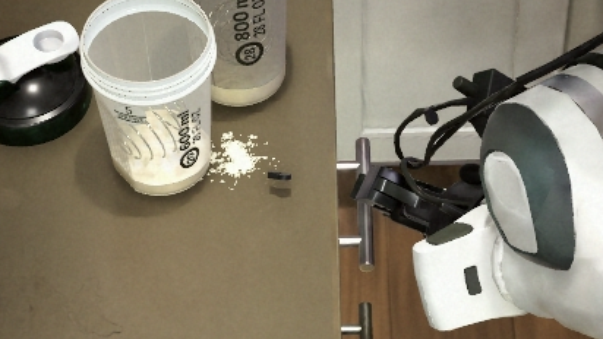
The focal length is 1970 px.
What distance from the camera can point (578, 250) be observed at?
4.076ft

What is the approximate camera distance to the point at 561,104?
4.046 feet

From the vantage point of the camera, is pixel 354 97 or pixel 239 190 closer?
pixel 239 190

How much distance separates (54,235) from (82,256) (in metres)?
0.028

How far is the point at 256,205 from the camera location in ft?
4.622

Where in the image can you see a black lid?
(35, 101)

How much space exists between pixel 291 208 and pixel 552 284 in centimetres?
21.7

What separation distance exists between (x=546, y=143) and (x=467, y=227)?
0.442 feet

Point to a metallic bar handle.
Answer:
[359,241]

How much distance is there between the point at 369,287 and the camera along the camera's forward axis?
8.209ft

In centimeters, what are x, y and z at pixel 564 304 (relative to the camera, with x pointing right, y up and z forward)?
(17.0, -8.7, 127.5)

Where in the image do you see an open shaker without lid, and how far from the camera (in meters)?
(161, 94), 1.315 meters

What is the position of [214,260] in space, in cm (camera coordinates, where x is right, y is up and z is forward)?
(-6.1, -6.4, 137.9)

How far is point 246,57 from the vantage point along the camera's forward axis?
1420 mm

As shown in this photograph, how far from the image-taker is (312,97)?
4.828 ft

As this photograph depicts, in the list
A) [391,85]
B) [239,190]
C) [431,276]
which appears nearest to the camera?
[431,276]

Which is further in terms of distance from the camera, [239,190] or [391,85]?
[391,85]

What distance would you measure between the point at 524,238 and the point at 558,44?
105.7 cm

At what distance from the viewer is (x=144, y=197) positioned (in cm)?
141.6

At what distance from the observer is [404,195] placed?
4.686 ft
